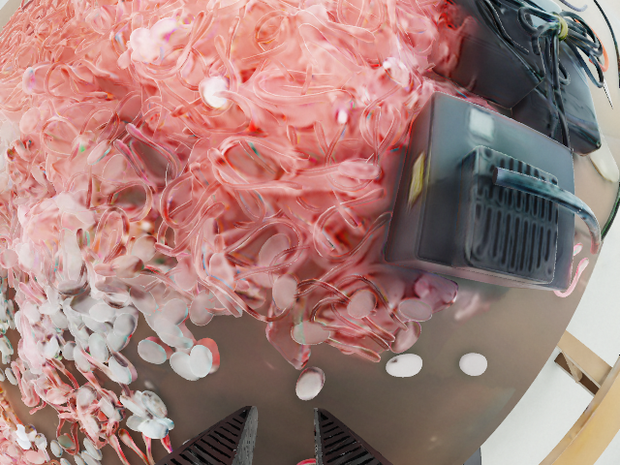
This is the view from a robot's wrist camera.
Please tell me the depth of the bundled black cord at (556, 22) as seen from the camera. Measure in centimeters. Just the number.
9.5
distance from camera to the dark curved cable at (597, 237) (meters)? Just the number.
0.079
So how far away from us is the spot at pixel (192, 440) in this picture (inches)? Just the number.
2.9
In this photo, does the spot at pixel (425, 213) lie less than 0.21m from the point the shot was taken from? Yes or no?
yes
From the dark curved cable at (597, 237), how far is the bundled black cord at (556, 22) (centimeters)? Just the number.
13.4
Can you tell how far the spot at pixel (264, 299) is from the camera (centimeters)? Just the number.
12.8
